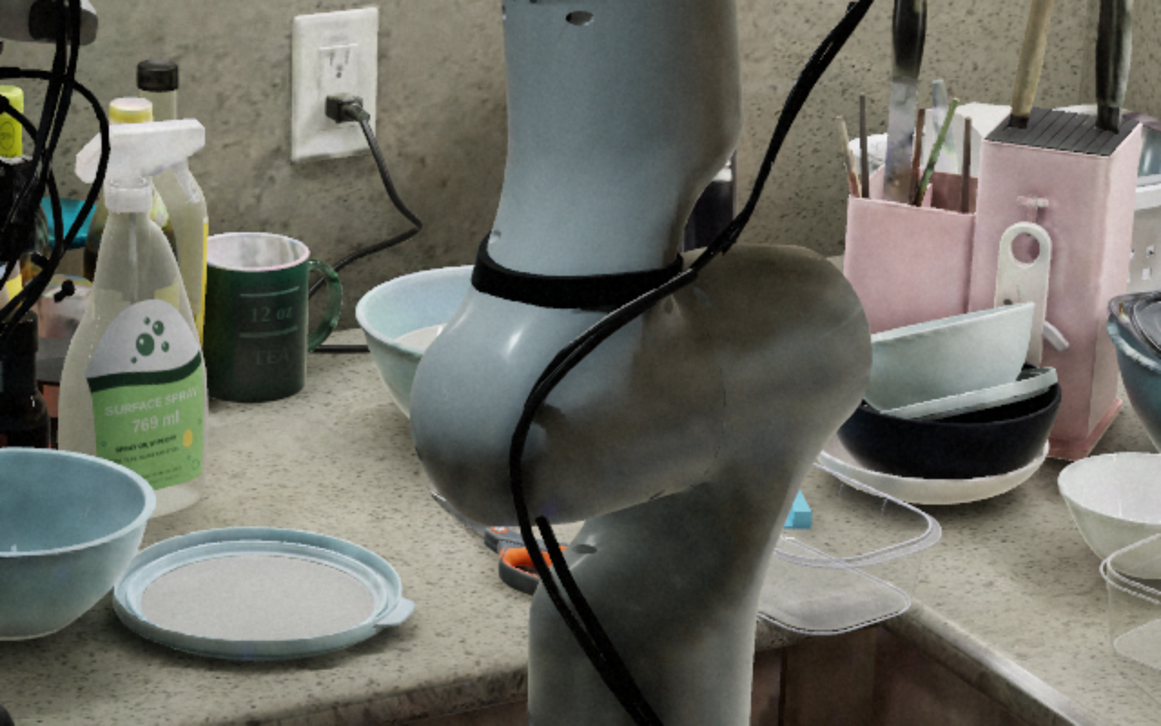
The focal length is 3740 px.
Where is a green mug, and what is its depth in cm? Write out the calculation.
Position in the image: (273, 323)
Opposite edges: (268, 402), (276, 234)
Apparent span = sqrt((276 - 268)**2 + (402 - 234)**2) = 168 px
Actual span ~ 13.3 cm
Distance = focal length * actual span / apparent span = 3740 * 13.3 / 168 = 296.1 cm
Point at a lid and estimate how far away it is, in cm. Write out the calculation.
Position in the image: (323, 585)
Opposite edges: (112, 593), (400, 593)
Apparent span = 400 - 112 = 288 px
Actual span ~ 19.0 cm
Distance = focal length * actual span / apparent span = 3740 * 19.0 / 288 = 246.7 cm
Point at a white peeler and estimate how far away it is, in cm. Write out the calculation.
Position in the image: (1014, 273)
Opposite edges: (994, 300), (1046, 291)
Apparent span = sqrt((1046 - 994)**2 + (300 - 291)**2) = 53 px
Actual span ~ 3.9 cm
Distance = focal length * actual span / apparent span = 3740 * 3.9 / 53 = 275.2 cm
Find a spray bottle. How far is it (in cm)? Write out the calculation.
Position in the image: (142, 307)
Opposite edges: (63, 363), (204, 363)
Apparent span = 204 - 63 = 141 px
Actual span ~ 9.9 cm
Distance = focal length * actual span / apparent span = 3740 * 9.9 / 141 = 262.6 cm
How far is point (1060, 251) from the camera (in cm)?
274.1
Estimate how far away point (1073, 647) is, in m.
2.452
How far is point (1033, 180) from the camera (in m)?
2.732
